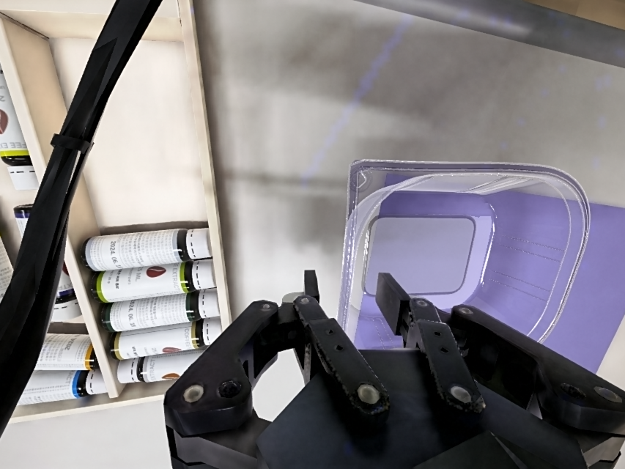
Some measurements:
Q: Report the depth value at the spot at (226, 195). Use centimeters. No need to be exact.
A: I'd estimate 19 centimeters.
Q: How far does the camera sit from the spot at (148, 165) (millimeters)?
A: It's about 175 millimeters away.
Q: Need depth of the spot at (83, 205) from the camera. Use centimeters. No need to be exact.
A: Estimated at 17 centimeters.
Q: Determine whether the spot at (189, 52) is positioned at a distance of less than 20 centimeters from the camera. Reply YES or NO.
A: YES
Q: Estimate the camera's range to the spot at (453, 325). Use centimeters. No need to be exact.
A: It's about 12 centimeters away.
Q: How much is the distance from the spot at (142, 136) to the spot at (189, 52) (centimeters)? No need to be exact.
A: It comes to 6 centimeters.
